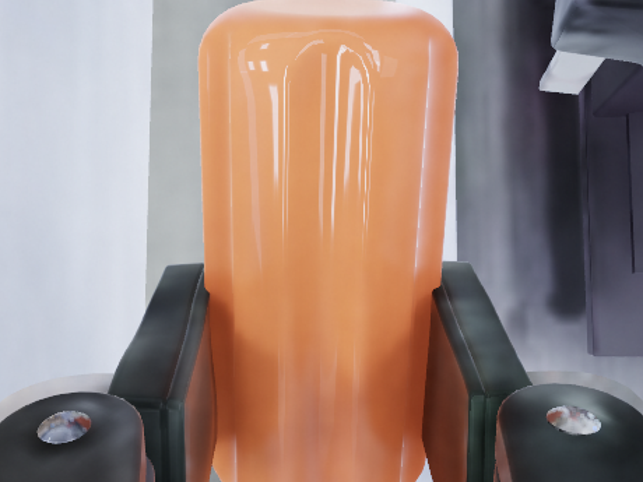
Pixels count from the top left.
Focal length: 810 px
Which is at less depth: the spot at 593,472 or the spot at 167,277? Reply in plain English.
Should be the spot at 593,472.
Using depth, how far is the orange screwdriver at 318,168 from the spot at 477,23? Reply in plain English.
I'd say 90.0 centimeters.
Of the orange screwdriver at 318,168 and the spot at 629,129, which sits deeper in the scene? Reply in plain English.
The spot at 629,129 lies farther out.
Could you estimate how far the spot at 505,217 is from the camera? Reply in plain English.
That's 91.0 centimeters.
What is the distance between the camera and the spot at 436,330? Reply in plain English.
It's roughly 9.3 centimeters from the lens.
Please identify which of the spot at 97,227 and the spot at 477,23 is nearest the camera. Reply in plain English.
The spot at 97,227, by the look of it.
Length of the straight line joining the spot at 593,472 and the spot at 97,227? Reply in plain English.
Around 18.9 centimeters, point to point.
